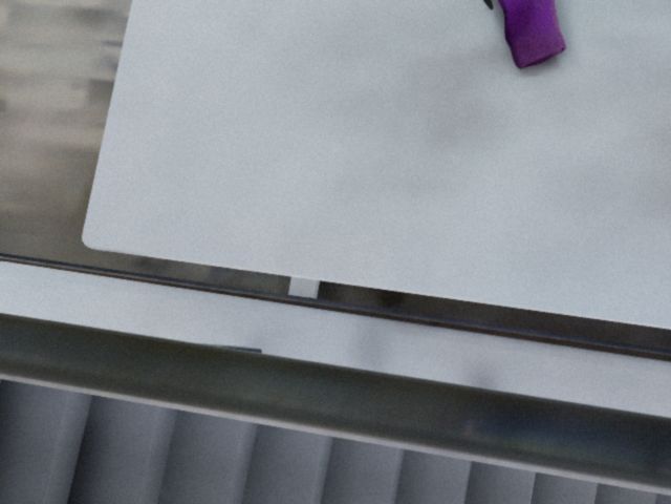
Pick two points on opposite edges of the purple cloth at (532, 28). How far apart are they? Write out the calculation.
True size ≈ 7.7 cm
Edge pixels: (505, 35), (558, 23)
Size in pixels = √((558 - 505)² + (35 - 23)²) = 54 px
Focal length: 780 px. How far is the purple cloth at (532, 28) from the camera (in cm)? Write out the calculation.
Depth = focal length × true size / size in pixels = 780 × 7.7 / 54 = 111.2 cm
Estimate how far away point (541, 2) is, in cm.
109.8
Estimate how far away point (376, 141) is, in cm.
113.8
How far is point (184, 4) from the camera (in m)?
1.228
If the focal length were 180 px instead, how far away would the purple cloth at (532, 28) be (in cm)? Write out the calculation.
Depth = focal length × true size / size in pixels = 180 × 7.7 / 54 = 25.7 cm
